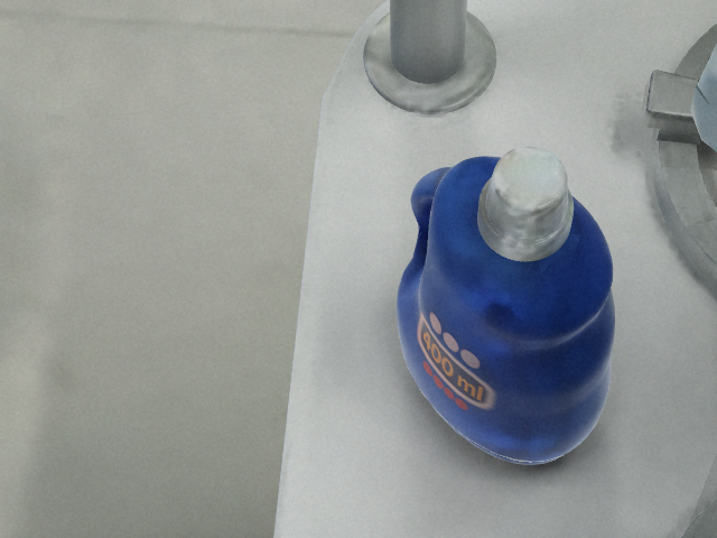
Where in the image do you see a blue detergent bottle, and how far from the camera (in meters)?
(534, 396), 0.543 meters

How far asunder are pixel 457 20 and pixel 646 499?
0.164 metres

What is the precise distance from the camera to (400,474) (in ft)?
1.943

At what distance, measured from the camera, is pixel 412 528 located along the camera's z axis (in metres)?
0.584

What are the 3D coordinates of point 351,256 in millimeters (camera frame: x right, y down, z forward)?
(-2, -4, 627)

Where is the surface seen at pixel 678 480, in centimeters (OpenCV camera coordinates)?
(9.8, 6.4, 59.1)

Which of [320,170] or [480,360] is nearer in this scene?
[480,360]

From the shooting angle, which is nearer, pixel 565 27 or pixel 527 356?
pixel 527 356

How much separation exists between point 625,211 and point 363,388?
10.6 cm

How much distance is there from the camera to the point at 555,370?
53.6cm

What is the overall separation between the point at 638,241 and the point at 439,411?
9.5cm

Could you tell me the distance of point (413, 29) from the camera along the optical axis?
2.047 ft

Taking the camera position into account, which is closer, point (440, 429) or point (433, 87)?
point (440, 429)

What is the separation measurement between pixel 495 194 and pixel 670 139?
0.155 metres

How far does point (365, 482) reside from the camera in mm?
591

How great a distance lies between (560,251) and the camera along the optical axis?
51.1 centimetres

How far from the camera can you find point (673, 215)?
2.045 feet

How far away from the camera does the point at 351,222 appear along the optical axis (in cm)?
63.2
